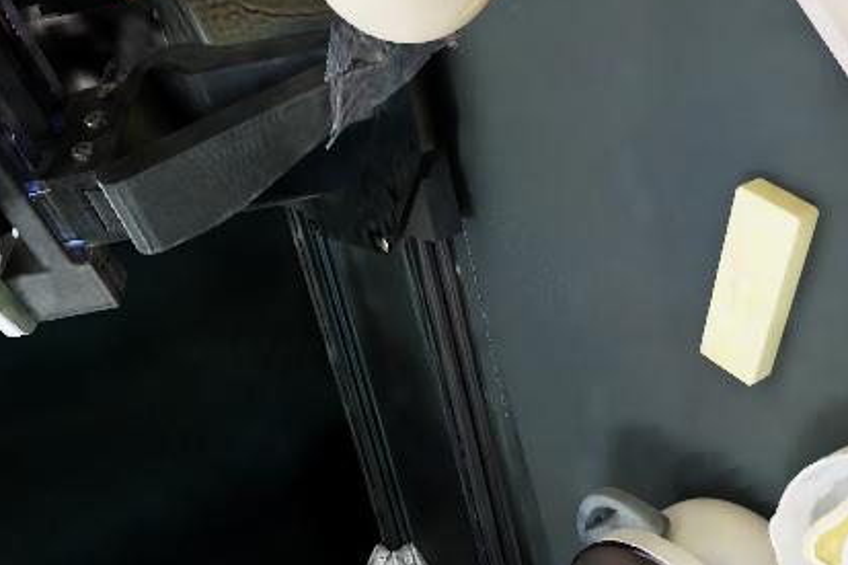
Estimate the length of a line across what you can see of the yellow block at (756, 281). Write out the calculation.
Physical size ≈ 2.8 cm
Edge pixels: (718, 270), (794, 293)
Size in pixels = √((794 - 718)² + (293 - 270)²) = 79 px
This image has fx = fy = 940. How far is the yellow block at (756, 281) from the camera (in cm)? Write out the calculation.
Depth = focal length × physical size / size in pixels = 940 × 2.8 / 79 = 33.3 cm
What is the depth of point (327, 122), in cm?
20.0
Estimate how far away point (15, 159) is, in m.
0.197
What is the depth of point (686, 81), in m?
0.339
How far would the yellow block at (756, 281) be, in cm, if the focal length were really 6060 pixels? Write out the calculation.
Depth = focal length × physical size / size in pixels = 6060 × 2.8 / 79 = 214.8 cm
